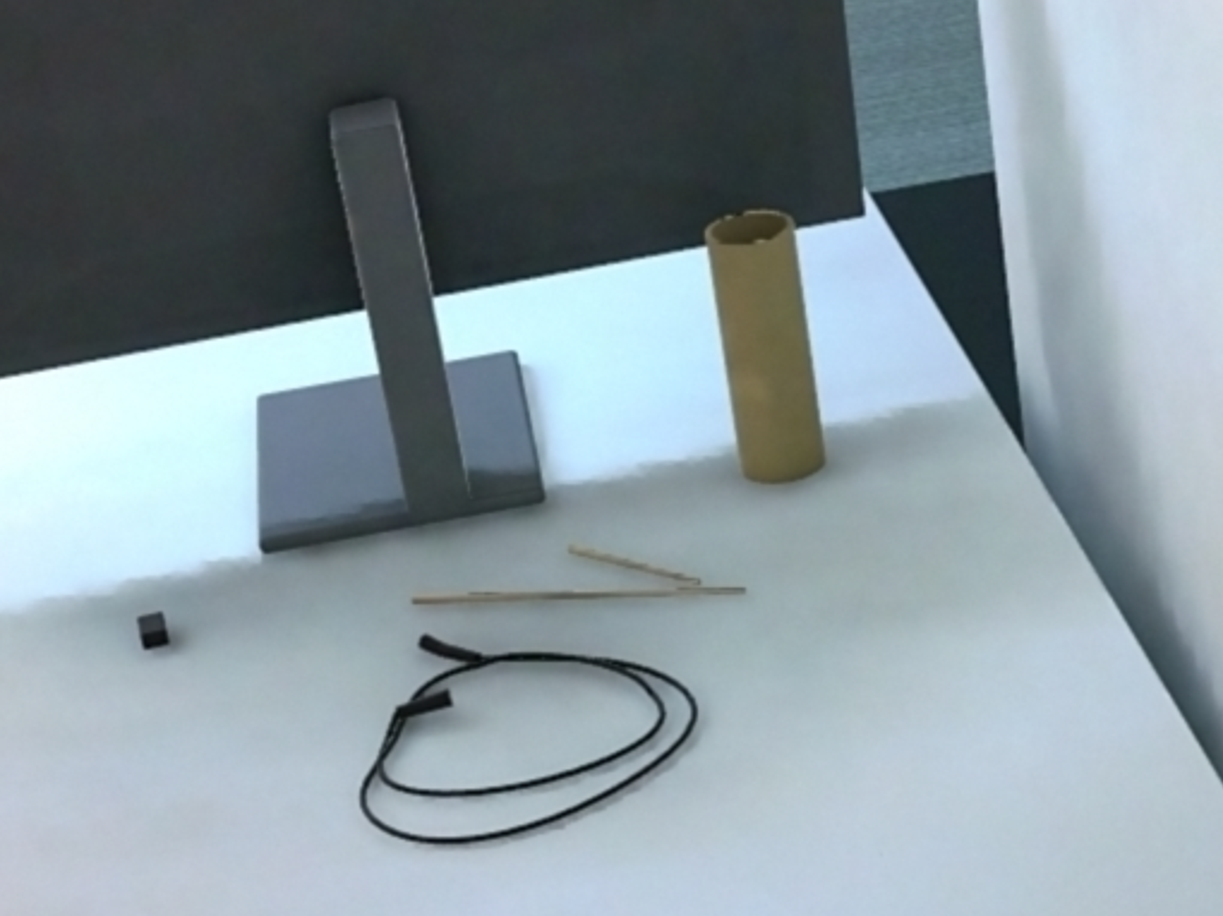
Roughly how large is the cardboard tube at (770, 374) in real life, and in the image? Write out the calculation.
Actual size ≈ 14.2 cm
Edge pixels: (747, 211), (785, 481)
Size in the image = √((785 - 747)² + (481 - 211)²) = 273 px
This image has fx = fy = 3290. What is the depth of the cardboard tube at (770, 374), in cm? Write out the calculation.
Depth = focal length × actual size / size in the image = 3290 × 14.2 / 273 = 171.1 cm
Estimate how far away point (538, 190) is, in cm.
172.2
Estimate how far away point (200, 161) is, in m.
1.672
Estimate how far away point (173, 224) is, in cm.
168.2
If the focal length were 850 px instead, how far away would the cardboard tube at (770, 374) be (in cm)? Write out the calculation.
Depth = focal length × actual size / size in the image = 850 × 14.2 / 273 = 44.2 cm
